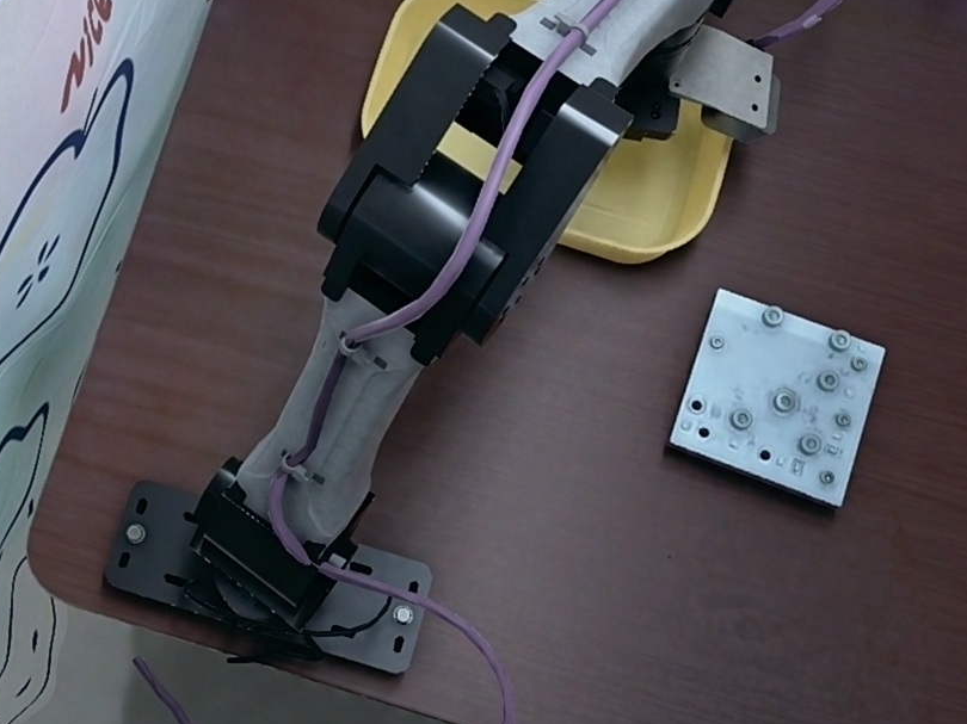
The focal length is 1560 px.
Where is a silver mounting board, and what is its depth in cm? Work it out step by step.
Position in the image: (733, 371)
Endpoints: (690, 367), (862, 430)
Span in the image = √((862 − 690)² + (430 − 367)²) = 183 px
Actual span ≈ 11.4 cm
Distance = focal length × actual span / span in the image = 1560 × 11.4 / 183 = 97.2 cm
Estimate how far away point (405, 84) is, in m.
0.668
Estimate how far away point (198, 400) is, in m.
1.057
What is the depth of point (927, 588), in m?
0.999
